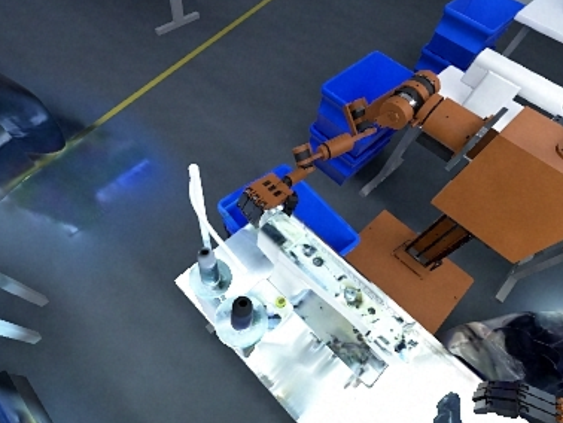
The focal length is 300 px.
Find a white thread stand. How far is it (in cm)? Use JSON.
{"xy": [195, 280], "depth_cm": 76.4}
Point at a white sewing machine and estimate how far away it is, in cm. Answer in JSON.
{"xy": [312, 295], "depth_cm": 107.8}
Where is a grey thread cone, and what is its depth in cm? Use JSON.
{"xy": [204, 262], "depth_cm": 63.7}
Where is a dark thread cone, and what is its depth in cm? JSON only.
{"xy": [239, 313], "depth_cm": 59.3}
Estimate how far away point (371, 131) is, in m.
1.225
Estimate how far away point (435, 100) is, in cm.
86.4
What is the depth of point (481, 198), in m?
0.872
